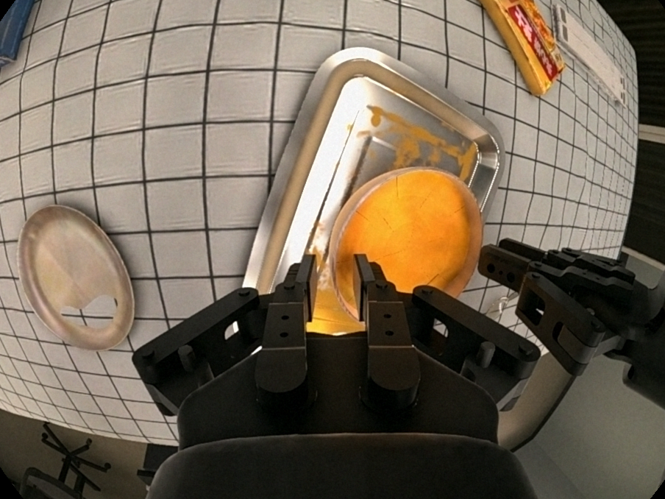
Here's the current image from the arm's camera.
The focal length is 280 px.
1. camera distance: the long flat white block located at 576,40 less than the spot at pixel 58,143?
no
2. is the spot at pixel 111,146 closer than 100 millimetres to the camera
no
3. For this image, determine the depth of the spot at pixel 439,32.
The camera is 17.7 centimetres from the spot at pixel 439,32.
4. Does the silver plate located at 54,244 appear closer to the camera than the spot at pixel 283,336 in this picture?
no
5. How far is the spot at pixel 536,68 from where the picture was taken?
18.7 centimetres from the camera.
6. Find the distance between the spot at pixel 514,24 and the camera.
Depth: 16.6 centimetres.
